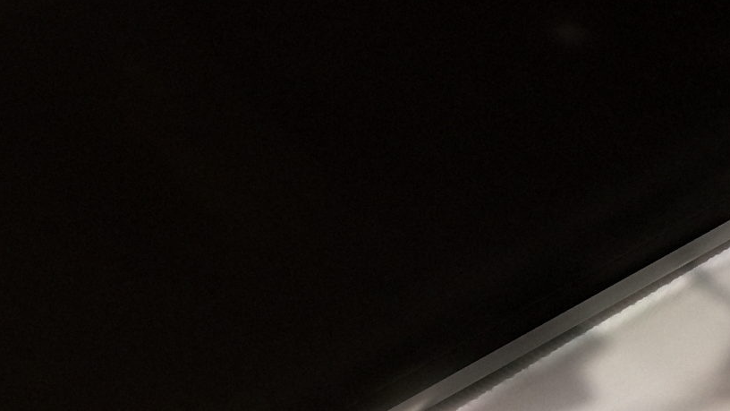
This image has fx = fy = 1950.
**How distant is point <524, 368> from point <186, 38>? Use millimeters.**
65 mm

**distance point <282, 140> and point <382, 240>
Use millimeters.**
20 mm

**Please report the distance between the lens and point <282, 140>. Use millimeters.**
263 mm

